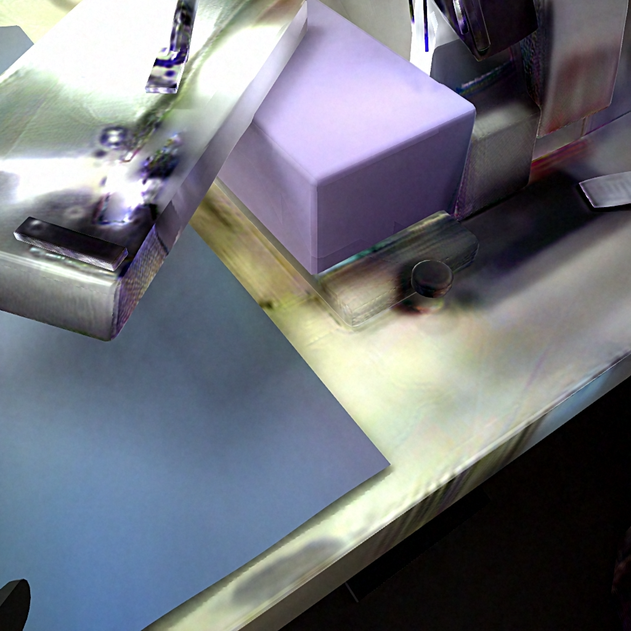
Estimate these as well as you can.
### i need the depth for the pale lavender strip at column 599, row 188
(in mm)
The depth is 424 millimeters.

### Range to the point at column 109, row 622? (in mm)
Roughly 261 millimeters.

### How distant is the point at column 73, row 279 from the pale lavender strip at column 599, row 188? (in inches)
About 12.9 inches apart.

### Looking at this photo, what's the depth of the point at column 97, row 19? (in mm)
The point at column 97, row 19 sits about 368 millimeters away.

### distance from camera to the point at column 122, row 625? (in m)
The camera is 0.260 meters from the point at column 122, row 625.

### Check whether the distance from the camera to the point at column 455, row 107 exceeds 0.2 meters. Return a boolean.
true

